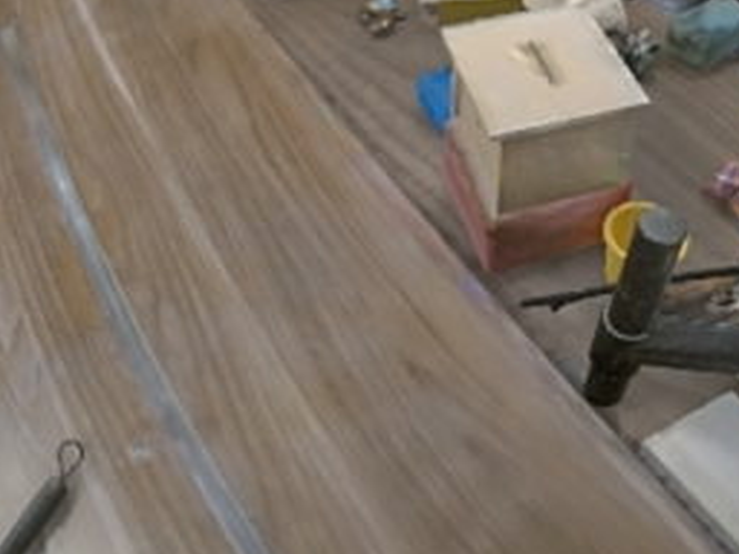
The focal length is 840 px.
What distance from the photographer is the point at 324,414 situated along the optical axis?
619mm

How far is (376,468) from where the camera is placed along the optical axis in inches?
23.17

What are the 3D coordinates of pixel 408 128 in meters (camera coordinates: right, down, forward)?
(0.042, -0.164, 0.923)

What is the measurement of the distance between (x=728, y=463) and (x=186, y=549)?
0.399 m

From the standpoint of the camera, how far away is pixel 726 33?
92.9cm

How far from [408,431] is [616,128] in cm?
30.5

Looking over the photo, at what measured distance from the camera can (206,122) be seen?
2.699 ft

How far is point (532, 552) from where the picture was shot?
0.539m

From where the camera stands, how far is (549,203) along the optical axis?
0.732 m

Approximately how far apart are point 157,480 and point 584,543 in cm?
30.4

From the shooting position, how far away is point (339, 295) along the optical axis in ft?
2.241

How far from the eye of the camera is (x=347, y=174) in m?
0.765

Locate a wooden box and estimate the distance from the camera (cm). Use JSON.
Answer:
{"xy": [529, 128], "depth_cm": 64.5}

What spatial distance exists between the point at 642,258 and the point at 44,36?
75.5 cm

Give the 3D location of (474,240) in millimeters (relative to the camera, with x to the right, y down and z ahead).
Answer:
(100, -34, 796)
